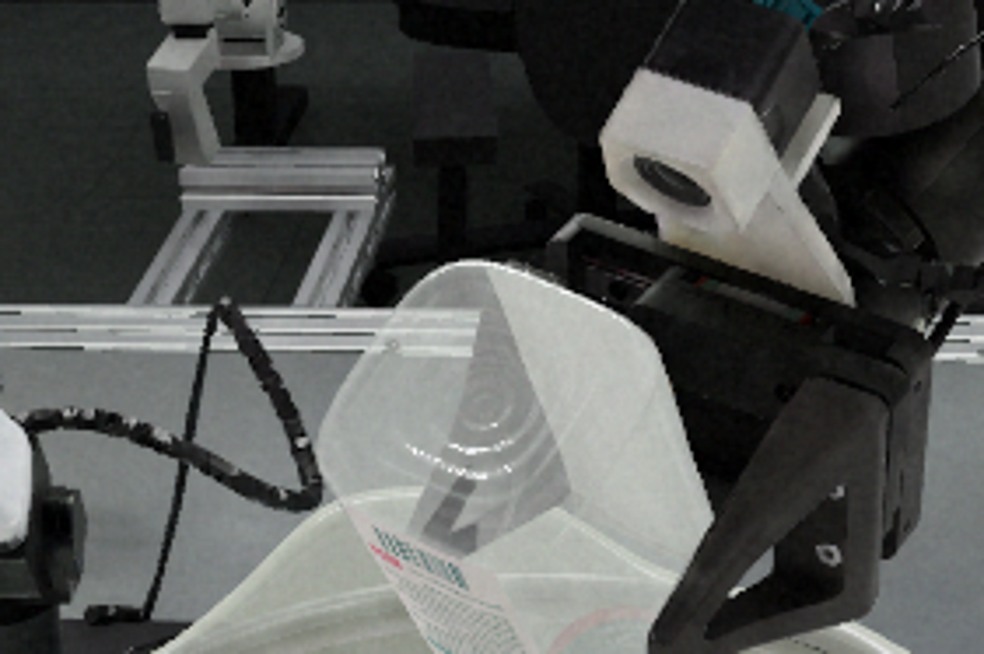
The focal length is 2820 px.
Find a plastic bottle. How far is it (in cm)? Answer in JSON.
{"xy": [558, 522], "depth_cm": 57.8}
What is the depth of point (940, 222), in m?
0.74
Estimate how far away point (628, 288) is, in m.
0.71
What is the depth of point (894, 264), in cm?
70.7
